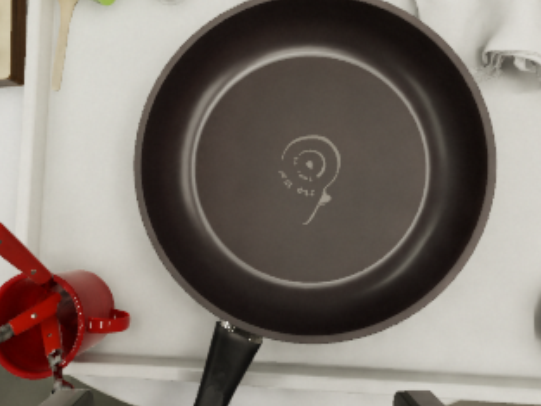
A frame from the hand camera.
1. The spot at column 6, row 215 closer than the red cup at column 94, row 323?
no
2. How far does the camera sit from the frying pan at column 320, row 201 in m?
0.473 m, roughly.
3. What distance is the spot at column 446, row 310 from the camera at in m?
0.464 m.
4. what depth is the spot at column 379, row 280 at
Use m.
That's 0.461 m.
